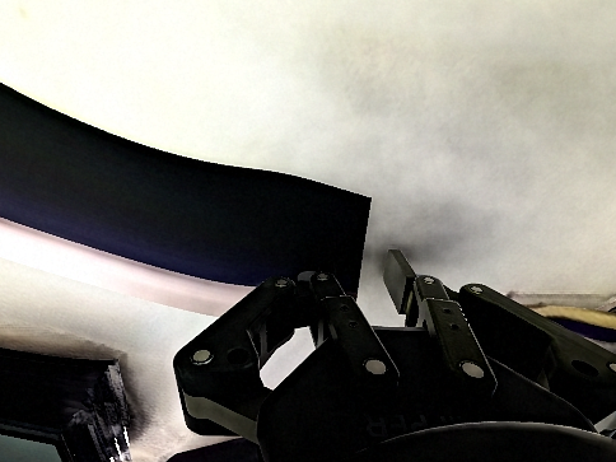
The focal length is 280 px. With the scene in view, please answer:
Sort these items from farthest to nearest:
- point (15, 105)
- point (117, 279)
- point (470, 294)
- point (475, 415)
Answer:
point (117, 279)
point (15, 105)
point (470, 294)
point (475, 415)

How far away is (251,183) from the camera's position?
0.155 metres

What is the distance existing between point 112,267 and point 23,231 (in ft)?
0.166

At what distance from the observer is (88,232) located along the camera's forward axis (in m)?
0.164

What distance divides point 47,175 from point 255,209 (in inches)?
4.31

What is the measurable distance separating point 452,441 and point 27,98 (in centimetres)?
20.8

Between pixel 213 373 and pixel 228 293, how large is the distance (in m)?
0.110

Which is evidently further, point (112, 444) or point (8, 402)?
point (112, 444)

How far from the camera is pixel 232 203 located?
15.8 cm

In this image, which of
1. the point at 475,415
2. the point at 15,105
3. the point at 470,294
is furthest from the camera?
the point at 15,105

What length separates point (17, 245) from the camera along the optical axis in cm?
16.8

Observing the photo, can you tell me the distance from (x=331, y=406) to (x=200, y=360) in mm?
37

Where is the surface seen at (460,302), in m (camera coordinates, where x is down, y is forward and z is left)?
(0.032, 0.117, -0.066)

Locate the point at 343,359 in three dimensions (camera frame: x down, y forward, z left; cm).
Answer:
(3.7, 7.5, -1.0)

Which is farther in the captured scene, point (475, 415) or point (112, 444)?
point (112, 444)

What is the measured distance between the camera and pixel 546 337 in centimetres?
9.0

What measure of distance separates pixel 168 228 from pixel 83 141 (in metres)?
0.057

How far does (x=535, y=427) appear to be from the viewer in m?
0.035

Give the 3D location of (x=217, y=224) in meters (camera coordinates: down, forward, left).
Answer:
(-0.002, 0.162, 0.051)

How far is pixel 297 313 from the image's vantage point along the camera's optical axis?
4.63 inches

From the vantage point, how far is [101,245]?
0.166 m

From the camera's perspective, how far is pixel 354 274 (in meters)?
0.171

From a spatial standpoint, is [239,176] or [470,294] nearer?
[470,294]
